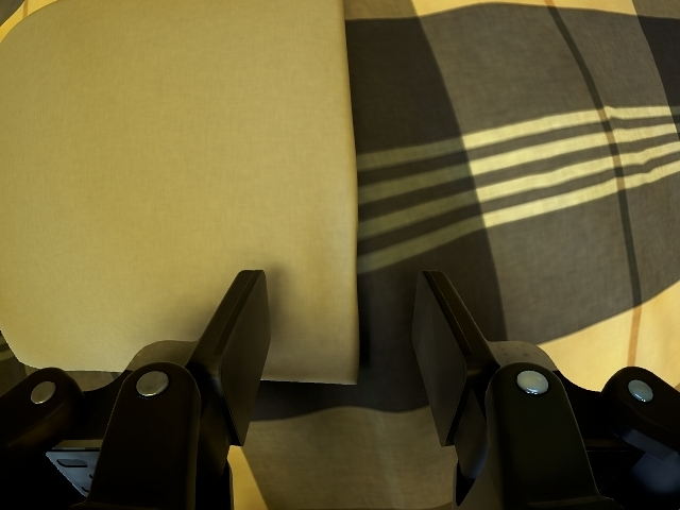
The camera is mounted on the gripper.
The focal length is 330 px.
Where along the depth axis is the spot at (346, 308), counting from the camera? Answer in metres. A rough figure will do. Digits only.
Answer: 0.11
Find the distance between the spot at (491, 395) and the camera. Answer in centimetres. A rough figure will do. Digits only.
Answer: 4
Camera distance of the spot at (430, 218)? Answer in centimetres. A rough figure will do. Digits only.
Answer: 13
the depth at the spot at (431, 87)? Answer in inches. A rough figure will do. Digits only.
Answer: 5
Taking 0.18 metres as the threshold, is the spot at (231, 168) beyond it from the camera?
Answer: No.
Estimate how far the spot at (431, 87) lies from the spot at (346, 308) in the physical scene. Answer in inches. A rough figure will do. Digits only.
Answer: 4
